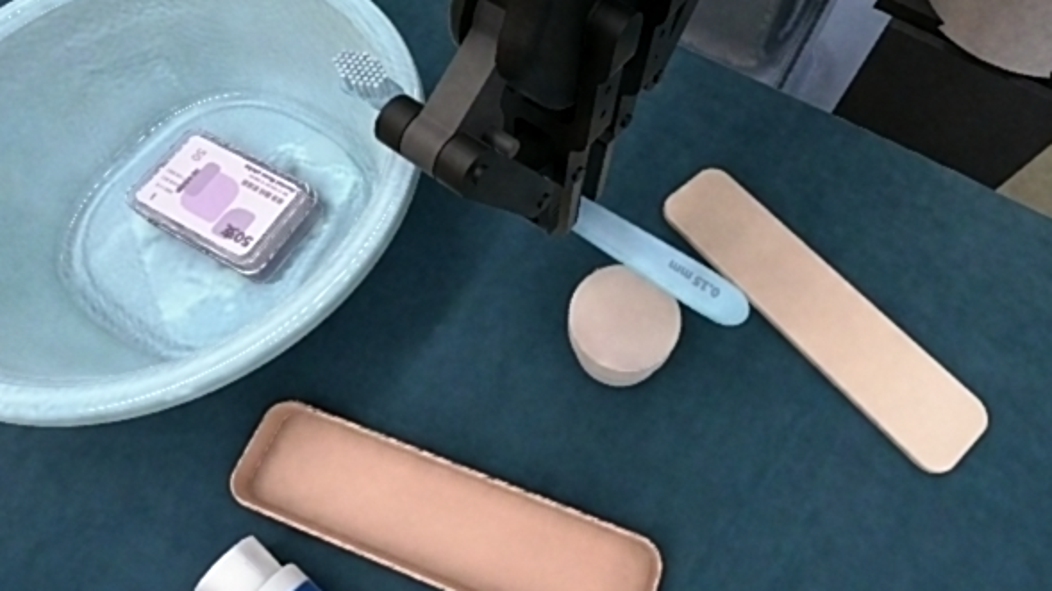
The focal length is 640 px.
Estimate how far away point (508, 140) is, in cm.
14.2
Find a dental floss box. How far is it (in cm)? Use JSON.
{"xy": [184, 193], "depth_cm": 35.4}
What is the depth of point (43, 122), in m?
0.361
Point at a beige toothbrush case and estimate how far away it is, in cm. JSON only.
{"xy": [481, 515], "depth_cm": 30.7}
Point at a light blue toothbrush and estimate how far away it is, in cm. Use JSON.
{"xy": [693, 275], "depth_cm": 22.2}
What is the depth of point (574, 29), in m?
0.137
